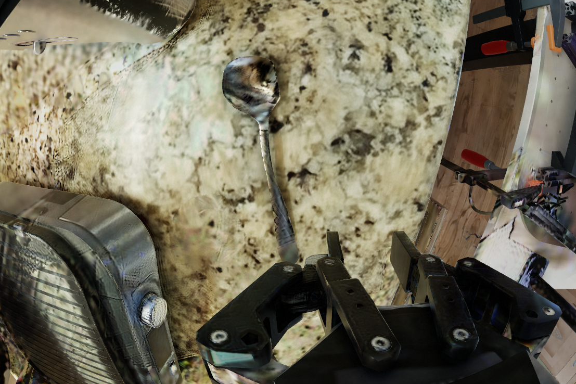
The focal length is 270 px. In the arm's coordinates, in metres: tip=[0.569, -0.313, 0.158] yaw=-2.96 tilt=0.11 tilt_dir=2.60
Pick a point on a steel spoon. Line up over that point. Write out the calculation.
Steel spoon: at (245, 94)
Going straight down, the gripper lands at: (343, 203)
Offset right in the picture ≈ -0.080 m
Offset up in the picture ≈ 0.094 m
Picture right, in the arm's axes = (cos(yaw), sin(yaw)) = (cos(-2.96), sin(-2.96)) = (-0.984, -0.181)
Picture up, in the arm's axes = (-sin(yaw), cos(yaw)) = (0.181, -0.984)
Move = offset right × picture right + offset up × picture up = -0.080 × (-0.984, -0.181) + 0.094 × (0.181, -0.984) = (0.096, -0.078) m
Goal = tip + move = (0.569, -0.313) + (0.096, -0.078) = (0.665, -0.391) m
Length of the move = √(0.096² + (-0.078)²) = 0.124 m
Already lined up (within 0.02 m)? 0.124 ≥ 0.02, so no
